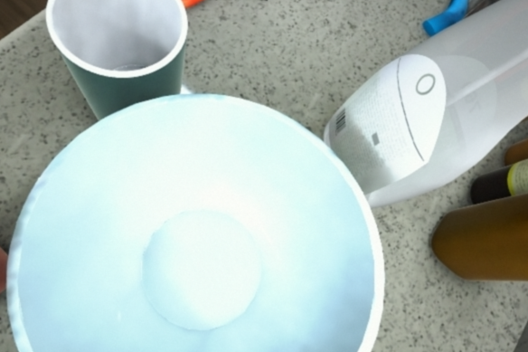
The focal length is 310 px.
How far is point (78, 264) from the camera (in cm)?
19.4
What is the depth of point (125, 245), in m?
0.222
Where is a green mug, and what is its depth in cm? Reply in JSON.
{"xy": [110, 59], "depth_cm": 29.1}
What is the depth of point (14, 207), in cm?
26.8
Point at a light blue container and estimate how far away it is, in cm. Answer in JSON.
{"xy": [131, 271], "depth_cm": 22.1}
